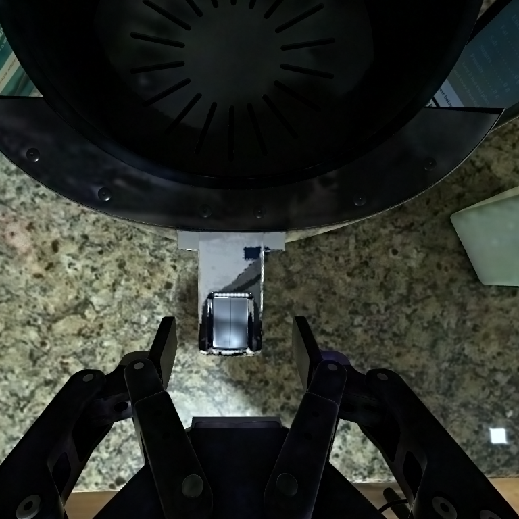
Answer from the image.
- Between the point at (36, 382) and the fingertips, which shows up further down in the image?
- In the image, the point at (36, 382) appears further down.
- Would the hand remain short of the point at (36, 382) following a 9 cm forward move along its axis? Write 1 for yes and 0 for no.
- 0
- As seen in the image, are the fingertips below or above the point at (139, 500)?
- In the image, the fingertips are above the point at (139, 500).
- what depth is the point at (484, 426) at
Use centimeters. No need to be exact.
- Maybe 27 cm.
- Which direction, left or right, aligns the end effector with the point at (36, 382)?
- The point at (36, 382)? left.
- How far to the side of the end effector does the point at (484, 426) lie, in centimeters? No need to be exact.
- That's 23 cm right.
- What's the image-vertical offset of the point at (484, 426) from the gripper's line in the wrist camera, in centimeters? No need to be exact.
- Estimate: 14 cm down.
